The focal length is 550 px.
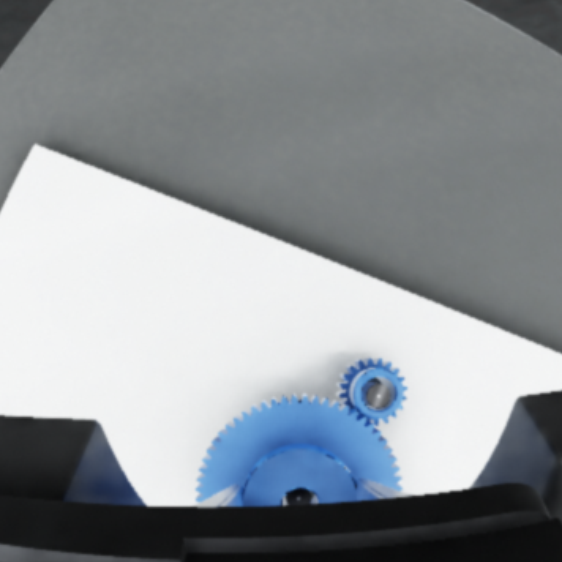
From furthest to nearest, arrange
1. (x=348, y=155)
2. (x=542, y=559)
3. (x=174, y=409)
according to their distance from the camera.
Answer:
(x=348, y=155)
(x=174, y=409)
(x=542, y=559)

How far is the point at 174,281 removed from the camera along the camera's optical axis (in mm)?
189

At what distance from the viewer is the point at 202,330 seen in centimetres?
18.7

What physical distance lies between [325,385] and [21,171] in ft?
0.46

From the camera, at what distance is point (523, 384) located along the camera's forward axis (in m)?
0.18

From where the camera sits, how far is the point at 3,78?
0.689 ft

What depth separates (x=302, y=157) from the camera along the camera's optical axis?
0.20 metres

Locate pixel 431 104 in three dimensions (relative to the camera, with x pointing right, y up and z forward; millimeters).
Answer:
(61, 71, 209)

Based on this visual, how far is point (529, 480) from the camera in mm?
47

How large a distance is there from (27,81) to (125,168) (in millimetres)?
66

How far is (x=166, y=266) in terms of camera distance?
19.0 centimetres

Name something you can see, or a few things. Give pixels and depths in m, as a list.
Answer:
- small blue gear (371,414): 0.162 m

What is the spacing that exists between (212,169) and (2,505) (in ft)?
0.58

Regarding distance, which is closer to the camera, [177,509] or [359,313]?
[177,509]

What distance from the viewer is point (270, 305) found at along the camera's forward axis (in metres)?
0.19

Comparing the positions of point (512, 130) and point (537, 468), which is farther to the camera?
point (512, 130)

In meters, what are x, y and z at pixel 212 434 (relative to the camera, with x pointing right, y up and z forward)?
(-0.023, -0.052, 0.181)
